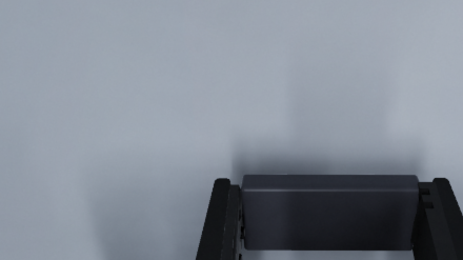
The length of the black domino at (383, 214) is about 1.7 in.
